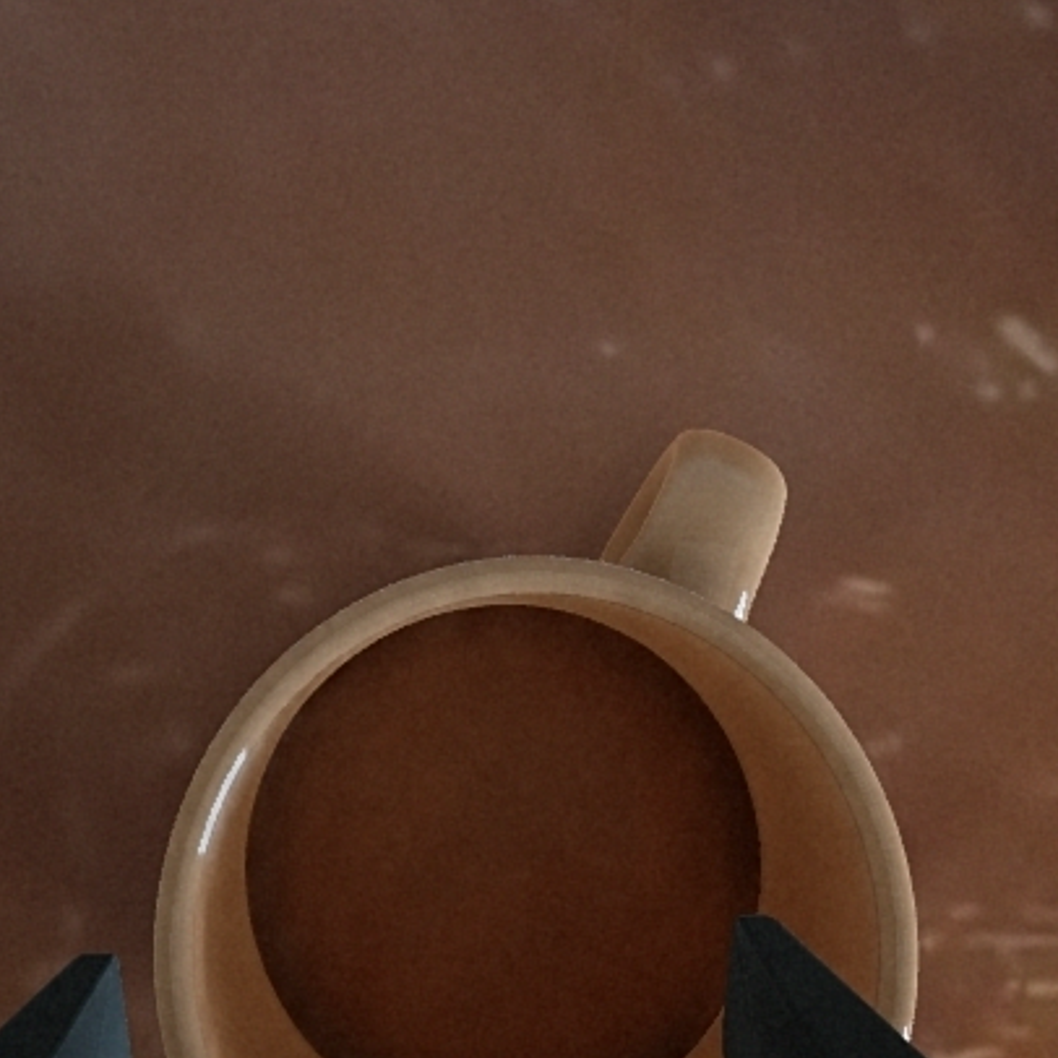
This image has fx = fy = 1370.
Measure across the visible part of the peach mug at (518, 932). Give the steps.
Actual size ~ 8.2 cm
Edge pixels: (164, 1048), (890, 811)
Size in pixels = sqrt((890 - 164)**2 + (1048 - 811)**2) = 764 px
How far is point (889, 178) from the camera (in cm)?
27.0
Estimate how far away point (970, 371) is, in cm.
26.4
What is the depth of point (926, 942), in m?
0.245
